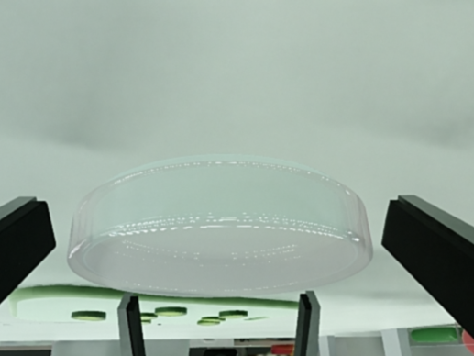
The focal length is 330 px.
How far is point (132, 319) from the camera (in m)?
0.160
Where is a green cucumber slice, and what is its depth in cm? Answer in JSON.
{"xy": [98, 314], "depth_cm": 32.3}
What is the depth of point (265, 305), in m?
0.327
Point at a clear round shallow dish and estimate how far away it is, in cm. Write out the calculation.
Position in the image: (253, 250)
Edge pixels: (70, 229), (369, 229)
Size in the image = 369 - 70 = 299 px
Real size: about 8.3 cm
Distance = focal length * real size / size in the image = 330 * 8.3 / 299 = 9.2 cm
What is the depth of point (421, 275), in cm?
6.8
